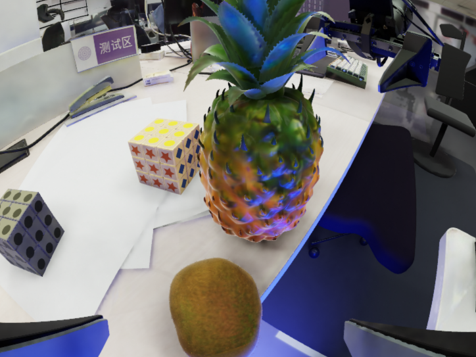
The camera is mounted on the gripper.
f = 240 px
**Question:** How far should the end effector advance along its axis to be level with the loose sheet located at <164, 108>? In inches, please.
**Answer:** approx. 13 inches

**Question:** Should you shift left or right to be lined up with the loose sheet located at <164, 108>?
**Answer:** left

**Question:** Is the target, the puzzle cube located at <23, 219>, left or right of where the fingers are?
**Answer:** left

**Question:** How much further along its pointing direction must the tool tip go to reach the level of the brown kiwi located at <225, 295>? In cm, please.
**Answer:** approx. 4 centimeters

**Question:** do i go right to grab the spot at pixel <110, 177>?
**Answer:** nope

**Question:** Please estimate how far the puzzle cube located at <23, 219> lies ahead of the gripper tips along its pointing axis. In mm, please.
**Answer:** approx. 68 millimeters

